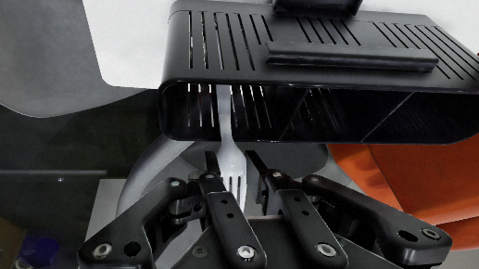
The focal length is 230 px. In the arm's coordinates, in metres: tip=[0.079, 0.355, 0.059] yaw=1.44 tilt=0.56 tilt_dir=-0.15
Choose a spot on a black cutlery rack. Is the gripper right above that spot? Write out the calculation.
Black cutlery rack: pixel (460, 100)
Spot straight below the gripper: (222, 119)
Offset right in the image ≈ 0.207 m
Offset up in the image ≈ 0.018 m
Image right, in the arm's axes = (cos(yaw), sin(yaw)) = (cos(1.44), sin(1.44)) = (0.130, 0.991)
Image up, in the arm's axes = (-sin(yaw), cos(yaw)) = (-0.991, 0.130)
Move = offset right × image right + offset up × image up = 0.207 × (0.130, 0.991) + 0.018 × (-0.991, 0.130) = (0.009, 0.207) m
Target = tip + move = (0.079, 0.355) + (0.009, 0.207) = (0.088, 0.562) m
Distance to move = √(0.009² + 0.207²) = 0.207 m
Lined up (within 0.02 m)? 0.207 ≥ 0.02, so no
